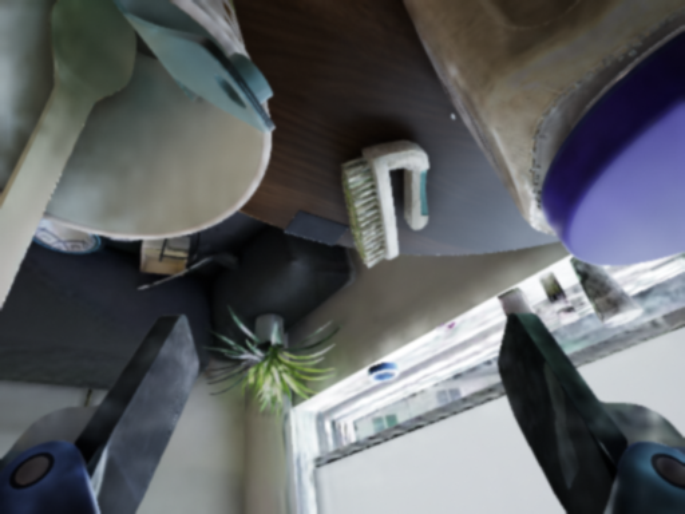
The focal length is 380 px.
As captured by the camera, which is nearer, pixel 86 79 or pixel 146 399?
pixel 146 399

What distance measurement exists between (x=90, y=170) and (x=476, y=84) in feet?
0.467

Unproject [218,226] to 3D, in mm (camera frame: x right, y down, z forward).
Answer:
(-391, -95, 1187)

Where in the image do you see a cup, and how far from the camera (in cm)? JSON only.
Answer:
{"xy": [610, 299], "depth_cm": 72.2}

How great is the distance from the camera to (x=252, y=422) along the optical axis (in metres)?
1.538

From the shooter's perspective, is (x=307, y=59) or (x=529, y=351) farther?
(x=307, y=59)

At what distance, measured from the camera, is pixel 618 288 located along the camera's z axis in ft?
2.401

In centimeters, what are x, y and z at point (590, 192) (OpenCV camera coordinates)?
(7.1, -1.9, 10.8)

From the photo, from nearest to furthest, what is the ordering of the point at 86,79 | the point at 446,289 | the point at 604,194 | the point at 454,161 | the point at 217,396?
the point at 604,194 < the point at 86,79 < the point at 454,161 < the point at 446,289 < the point at 217,396

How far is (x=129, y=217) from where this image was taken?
0.139m

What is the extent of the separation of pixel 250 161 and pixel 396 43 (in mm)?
138

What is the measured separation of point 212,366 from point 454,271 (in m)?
1.138

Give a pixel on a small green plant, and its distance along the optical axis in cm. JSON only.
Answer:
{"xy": [273, 339], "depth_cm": 119.5}

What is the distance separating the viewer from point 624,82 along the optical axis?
0.318 feet

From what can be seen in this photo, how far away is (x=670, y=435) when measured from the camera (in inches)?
2.72

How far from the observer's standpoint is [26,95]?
0.127m

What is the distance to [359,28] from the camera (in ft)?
0.673

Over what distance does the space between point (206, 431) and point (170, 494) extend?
23.2cm

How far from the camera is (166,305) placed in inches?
50.04
